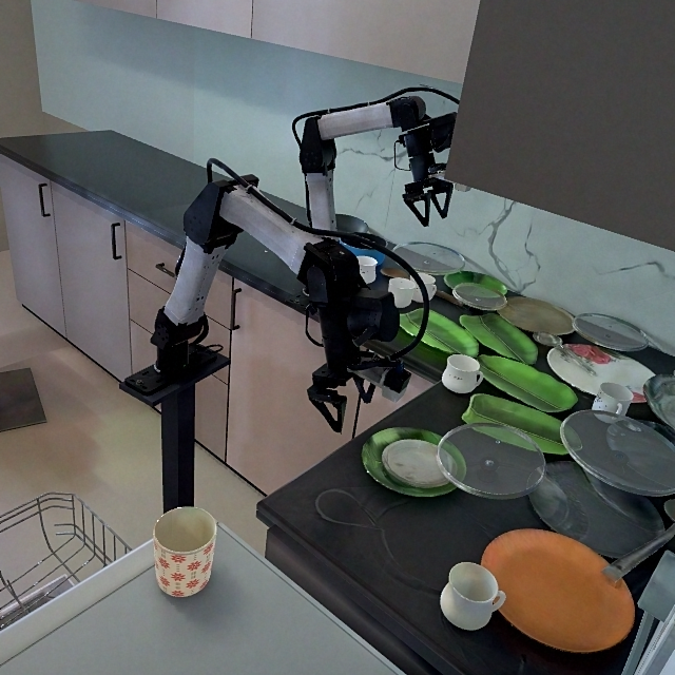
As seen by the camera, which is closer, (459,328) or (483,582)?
(483,582)

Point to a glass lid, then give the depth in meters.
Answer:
(589, 440), 1.192 meters

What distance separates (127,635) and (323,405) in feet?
1.37

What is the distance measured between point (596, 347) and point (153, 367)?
1.09 meters

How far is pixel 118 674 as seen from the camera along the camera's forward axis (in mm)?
742

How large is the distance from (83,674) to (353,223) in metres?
1.68

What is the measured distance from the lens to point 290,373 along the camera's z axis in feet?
5.98

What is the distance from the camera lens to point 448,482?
1.06m

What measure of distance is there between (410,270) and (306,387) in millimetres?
896

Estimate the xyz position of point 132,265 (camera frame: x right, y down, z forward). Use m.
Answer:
(-0.733, -0.258, 2.231)

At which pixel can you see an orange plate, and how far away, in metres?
(538, 604), 0.890 metres

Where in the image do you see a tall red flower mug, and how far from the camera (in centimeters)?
[180,564], 79.8 centimeters

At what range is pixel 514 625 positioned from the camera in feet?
2.72

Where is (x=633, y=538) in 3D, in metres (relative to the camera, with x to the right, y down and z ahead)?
(0.488, 0.331, 1.029)

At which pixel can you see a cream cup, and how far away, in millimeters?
[473,589], 883 millimeters

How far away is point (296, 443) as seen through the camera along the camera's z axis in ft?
6.24

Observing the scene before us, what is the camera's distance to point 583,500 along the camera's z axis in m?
1.10

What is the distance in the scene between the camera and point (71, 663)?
746mm

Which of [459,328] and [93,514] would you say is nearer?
[93,514]

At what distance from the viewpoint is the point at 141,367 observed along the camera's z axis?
7.915ft

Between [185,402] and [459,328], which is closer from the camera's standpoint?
[185,402]

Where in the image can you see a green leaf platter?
(495, 340)
